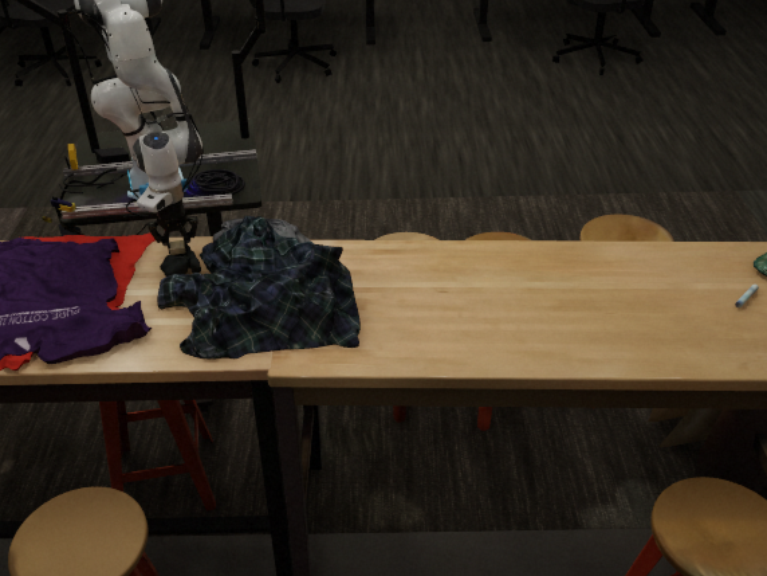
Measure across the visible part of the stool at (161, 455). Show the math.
True size ≈ 30.0 cm
Opposite edges: (107, 457), (199, 455)
Apparent size = √((199 - 107)² + (457 - 455)²) = 92 px
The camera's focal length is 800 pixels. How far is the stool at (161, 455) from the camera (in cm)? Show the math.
Distance from the camera = focal length · true size / apparent size = 800 · 30.0 / 92 = 260.9 cm
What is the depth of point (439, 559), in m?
2.692
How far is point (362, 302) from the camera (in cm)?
217.9
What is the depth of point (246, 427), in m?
3.175
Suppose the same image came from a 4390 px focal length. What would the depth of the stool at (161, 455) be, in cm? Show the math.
Distance from the camera = focal length · true size / apparent size = 4390 · 30.0 / 92 = 1431.5 cm
